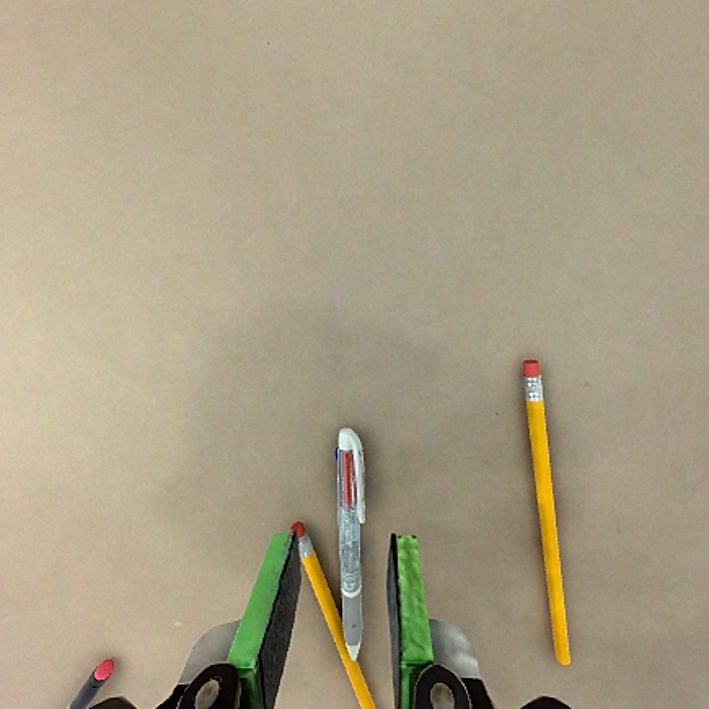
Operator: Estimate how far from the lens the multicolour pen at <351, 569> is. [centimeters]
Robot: 15.1 centimeters.
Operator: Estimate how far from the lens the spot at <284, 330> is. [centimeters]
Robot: 13.3 centimeters.
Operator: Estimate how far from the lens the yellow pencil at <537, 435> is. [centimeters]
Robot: 13.0 centimeters.
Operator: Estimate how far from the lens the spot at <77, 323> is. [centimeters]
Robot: 13.9 centimeters.
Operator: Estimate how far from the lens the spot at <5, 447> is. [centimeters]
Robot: 16.0 centimeters.
